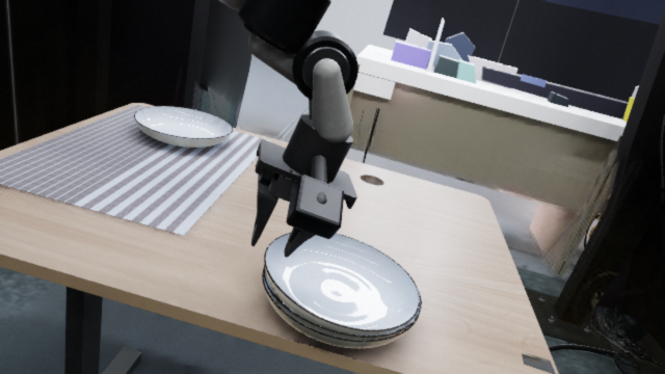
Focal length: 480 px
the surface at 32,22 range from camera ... 1.76 metres
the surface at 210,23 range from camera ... 2.08 metres
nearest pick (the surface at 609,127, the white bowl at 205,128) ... the white bowl at 205,128
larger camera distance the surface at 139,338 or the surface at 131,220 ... the surface at 139,338
